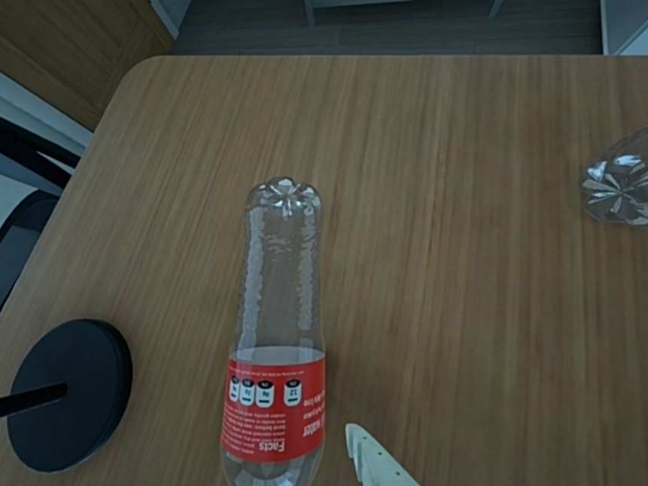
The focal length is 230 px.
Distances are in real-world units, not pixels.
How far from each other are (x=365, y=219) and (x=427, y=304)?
0.085m

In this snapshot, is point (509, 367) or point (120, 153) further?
point (120, 153)

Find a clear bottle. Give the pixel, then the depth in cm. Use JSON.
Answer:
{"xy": [289, 217], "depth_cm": 15.4}

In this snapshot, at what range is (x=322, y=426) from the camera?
141 millimetres

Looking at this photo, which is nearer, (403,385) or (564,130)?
(403,385)

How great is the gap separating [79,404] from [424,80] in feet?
1.419

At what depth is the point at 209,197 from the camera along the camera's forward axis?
24.0 cm

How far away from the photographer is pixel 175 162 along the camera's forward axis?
0.258 metres

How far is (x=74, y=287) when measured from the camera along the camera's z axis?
0.233 meters

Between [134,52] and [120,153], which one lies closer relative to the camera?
[120,153]

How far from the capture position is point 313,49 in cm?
128.3

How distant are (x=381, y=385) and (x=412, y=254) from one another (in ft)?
0.340

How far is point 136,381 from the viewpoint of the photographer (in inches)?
7.84

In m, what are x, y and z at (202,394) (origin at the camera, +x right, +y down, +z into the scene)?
(-0.102, 0.126, 0.189)

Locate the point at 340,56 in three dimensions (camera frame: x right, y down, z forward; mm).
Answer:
(17, -211, 265)

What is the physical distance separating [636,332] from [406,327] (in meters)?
0.144

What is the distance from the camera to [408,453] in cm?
16.3

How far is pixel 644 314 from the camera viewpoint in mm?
168
